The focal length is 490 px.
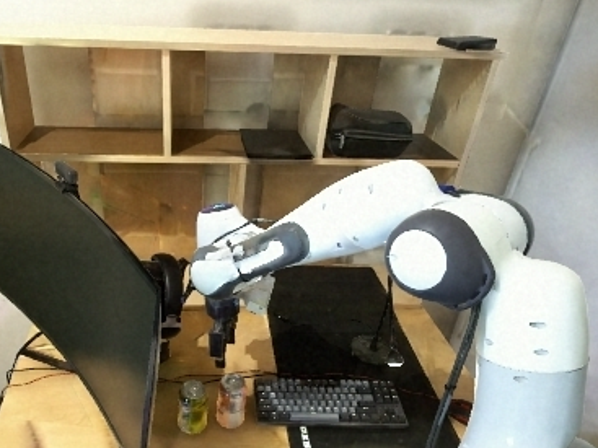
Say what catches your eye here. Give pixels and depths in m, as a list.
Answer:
- black computer monitor (79, 271): 0.903 m
- yellow can (197, 414): 1.039 m
- black zipped case (382, 132): 1.343 m

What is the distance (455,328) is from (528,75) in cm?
96.8

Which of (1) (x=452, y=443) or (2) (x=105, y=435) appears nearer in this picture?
(2) (x=105, y=435)

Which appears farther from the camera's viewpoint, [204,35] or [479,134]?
[479,134]

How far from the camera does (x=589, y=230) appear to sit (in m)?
1.52

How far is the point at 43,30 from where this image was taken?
3.815 feet

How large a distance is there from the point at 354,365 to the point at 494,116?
92.7cm

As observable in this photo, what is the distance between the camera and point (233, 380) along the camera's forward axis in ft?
3.54

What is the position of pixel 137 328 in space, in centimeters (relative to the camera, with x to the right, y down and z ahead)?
(-25.5, 16.4, 73.0)

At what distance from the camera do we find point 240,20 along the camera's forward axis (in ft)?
4.69

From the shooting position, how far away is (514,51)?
1.66 m

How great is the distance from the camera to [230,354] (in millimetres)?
1325

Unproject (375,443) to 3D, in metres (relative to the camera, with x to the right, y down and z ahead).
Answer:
(0.167, 0.508, 1.128)

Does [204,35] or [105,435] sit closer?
[105,435]

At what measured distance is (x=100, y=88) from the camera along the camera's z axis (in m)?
1.37

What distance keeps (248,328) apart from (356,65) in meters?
0.81

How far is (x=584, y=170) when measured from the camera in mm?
1552

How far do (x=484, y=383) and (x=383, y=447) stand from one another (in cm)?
61.0
